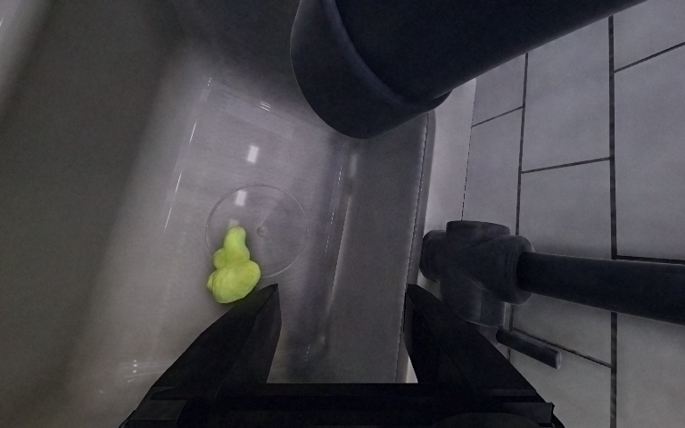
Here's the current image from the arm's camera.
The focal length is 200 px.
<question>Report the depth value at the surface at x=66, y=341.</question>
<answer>8.6 centimeters.</answer>
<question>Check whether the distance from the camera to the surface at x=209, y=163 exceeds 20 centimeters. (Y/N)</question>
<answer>N.</answer>
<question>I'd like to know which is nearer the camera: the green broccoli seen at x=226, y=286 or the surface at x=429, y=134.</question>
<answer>The green broccoli seen at x=226, y=286.</answer>
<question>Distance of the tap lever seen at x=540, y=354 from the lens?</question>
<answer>8.7 centimeters.</answer>
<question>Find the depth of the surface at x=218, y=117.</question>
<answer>13.2 centimeters.</answer>
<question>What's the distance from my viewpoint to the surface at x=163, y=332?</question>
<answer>11.6 centimeters.</answer>
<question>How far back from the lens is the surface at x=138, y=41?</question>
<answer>8.9 centimeters.</answer>
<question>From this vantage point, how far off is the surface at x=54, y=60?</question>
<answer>6.3 centimeters.</answer>
